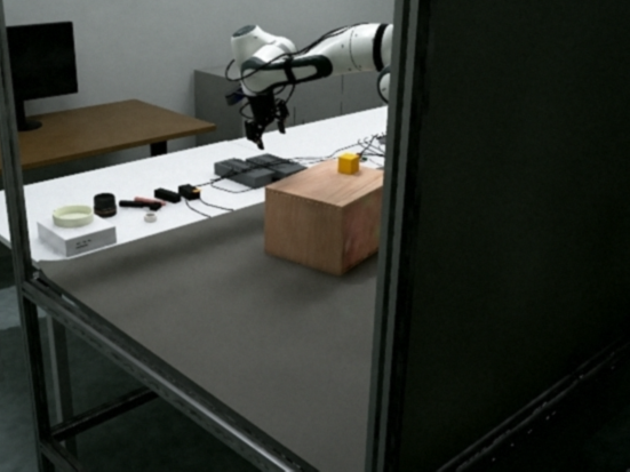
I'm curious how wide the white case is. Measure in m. 0.21 meters
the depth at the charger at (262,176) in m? 2.76 meters
